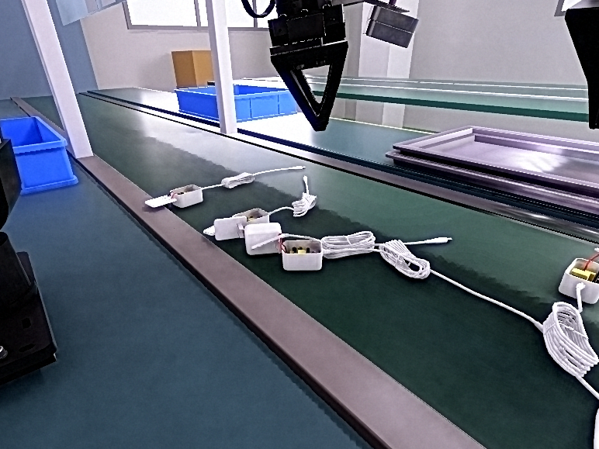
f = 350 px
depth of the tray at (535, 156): 30 inches.
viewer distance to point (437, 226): 21 inches.
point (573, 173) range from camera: 26 inches.
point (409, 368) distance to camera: 11 inches.
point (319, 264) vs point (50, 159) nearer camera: Point (319, 264).
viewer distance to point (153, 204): 22 inches.
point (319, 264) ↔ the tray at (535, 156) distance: 24 inches.
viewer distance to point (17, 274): 12 inches.
